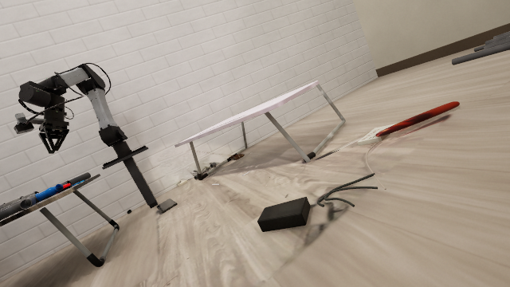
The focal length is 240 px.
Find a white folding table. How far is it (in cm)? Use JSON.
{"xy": [216, 128], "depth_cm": 92.4}
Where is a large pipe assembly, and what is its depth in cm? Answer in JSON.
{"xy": [50, 190], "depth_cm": 74.3}
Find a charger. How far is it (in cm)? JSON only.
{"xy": [286, 218], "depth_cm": 49.1}
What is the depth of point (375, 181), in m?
0.53
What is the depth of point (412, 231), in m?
0.35
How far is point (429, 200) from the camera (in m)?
0.40
